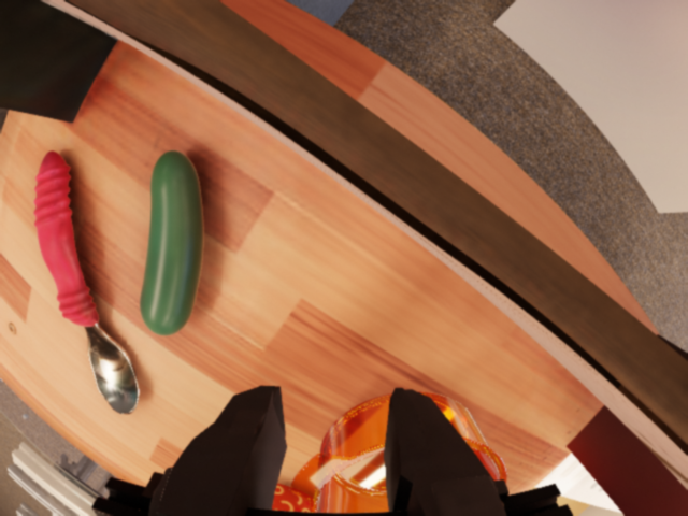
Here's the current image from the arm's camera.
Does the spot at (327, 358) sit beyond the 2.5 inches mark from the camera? Yes.
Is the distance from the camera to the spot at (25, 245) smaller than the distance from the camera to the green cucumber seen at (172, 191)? No.
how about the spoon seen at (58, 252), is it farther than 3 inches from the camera Yes.
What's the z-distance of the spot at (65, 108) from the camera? Somewhere near 4.1 inches.
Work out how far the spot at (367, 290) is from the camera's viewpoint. Maybe 5.3 inches.
